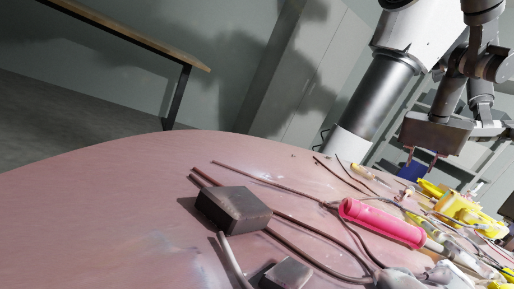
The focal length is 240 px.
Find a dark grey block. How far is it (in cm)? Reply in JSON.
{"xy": [226, 213], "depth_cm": 19.3}
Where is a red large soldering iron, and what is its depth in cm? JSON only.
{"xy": [390, 225], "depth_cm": 34.1}
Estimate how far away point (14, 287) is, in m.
0.105
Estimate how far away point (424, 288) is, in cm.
21.4
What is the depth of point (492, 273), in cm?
29.0
